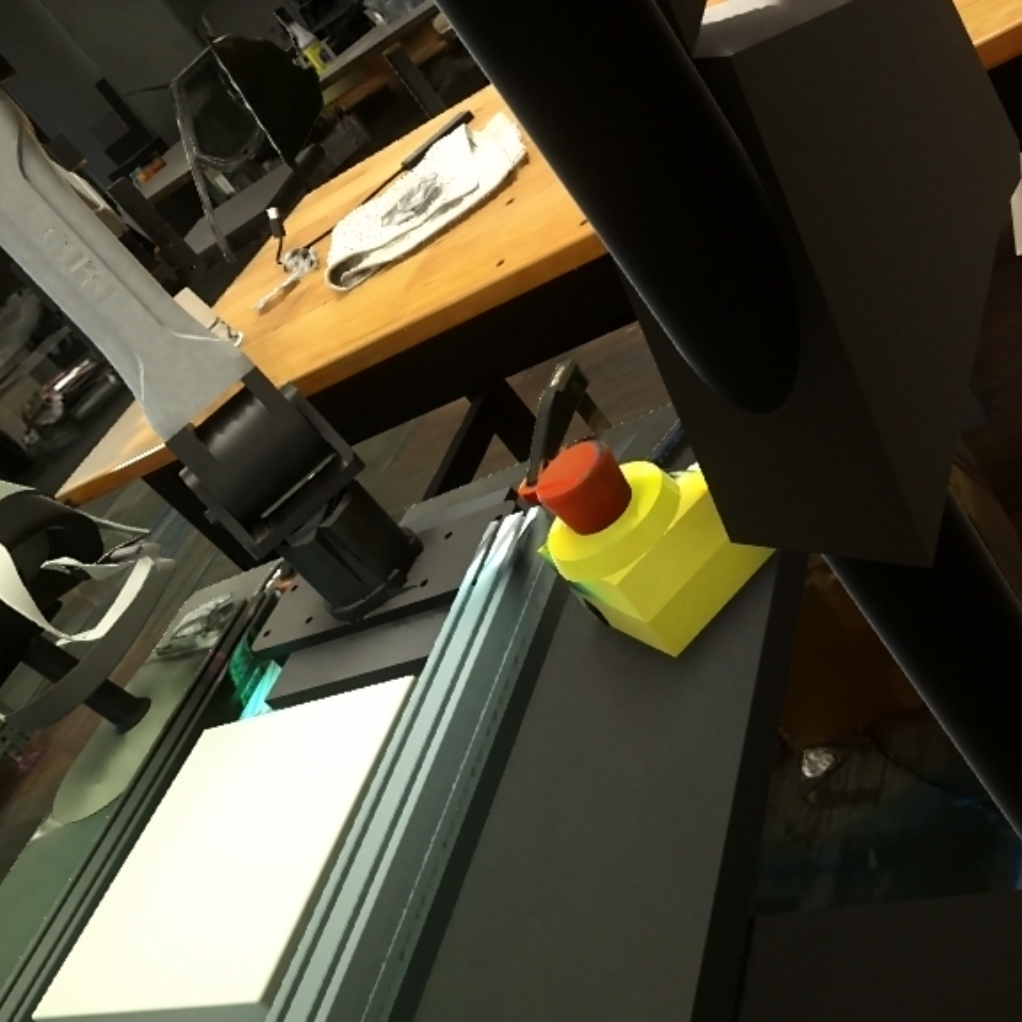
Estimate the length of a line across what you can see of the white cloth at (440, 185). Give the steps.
Actual size ~ 24.0 cm
Edge pixels: (325, 281), (516, 124)
Size in the image = sqrt((516 - 325)**2 + (281 - 124)**2) = 247 px
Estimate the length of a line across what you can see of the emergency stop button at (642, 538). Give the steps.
Actual size ~ 10.7 cm
Edge pixels: (559, 455), (716, 613)
Size in the image = sqrt((716 - 559)**2 + (613 - 455)**2) = 223 px
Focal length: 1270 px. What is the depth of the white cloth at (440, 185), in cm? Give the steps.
Distance from the camera = focal length * actual size / size in the image = 1270 * 24.0 / 247 = 123.4 cm
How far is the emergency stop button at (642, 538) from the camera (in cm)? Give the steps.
Distance from the camera = focal length * actual size / size in the image = 1270 * 10.7 / 223 = 60.9 cm
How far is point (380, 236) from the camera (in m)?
1.17
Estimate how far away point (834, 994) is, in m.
0.45
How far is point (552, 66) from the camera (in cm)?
22.7
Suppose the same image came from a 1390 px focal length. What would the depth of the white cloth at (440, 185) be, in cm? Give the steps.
Distance from the camera = focal length * actual size / size in the image = 1390 * 24.0 / 247 = 135.1 cm
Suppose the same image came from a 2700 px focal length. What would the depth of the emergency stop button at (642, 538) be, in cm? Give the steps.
Distance from the camera = focal length * actual size / size in the image = 2700 * 10.7 / 223 = 129.6 cm
